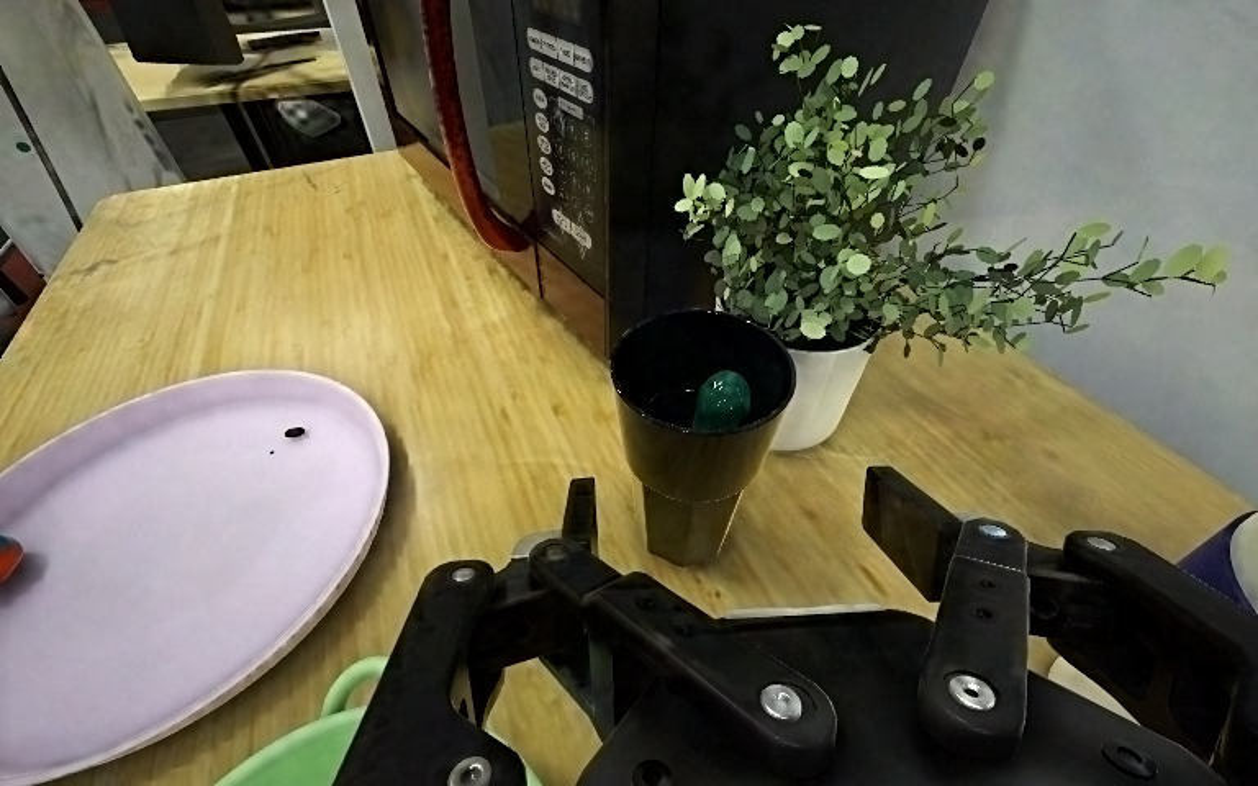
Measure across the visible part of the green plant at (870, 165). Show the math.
Actual size ≈ 13.7 cm
Opposite edges: (829, 69), (944, 335)
Apparent size = √((944 - 829)² + (335 - 69)²) = 290 px
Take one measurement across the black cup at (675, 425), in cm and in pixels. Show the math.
Actual size ≈ 6.9 cm
Opposite edges: (614, 399), (762, 464)
Apparent size = √((762 - 614)² + (464 - 399)²) = 162 px
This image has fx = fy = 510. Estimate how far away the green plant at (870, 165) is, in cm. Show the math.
Distance = focal length × actual size / apparent size = 510 × 13.7 / 290 = 24.1 cm
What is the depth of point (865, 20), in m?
0.320
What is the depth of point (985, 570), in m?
0.093
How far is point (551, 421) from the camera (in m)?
0.367
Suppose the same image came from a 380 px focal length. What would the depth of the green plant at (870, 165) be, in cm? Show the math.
Distance = focal length × actual size / apparent size = 380 × 13.7 / 290 = 18.0 cm
